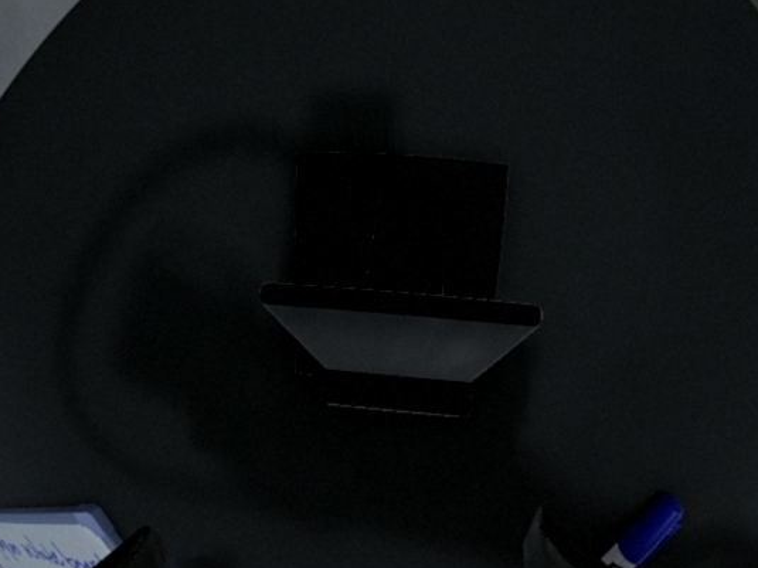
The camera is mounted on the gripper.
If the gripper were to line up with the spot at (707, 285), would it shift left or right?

Right.

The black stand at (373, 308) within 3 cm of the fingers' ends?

No.

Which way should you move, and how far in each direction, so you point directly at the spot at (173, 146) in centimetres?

Left: 7 cm, up: 9 cm.

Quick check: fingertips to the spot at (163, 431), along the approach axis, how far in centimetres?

Approx. 10 cm.

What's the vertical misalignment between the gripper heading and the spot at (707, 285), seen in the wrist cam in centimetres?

Up: 5 cm.

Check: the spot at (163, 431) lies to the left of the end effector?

Yes.

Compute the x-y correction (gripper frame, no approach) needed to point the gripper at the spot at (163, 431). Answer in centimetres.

Left: 9 cm, down: 4 cm.

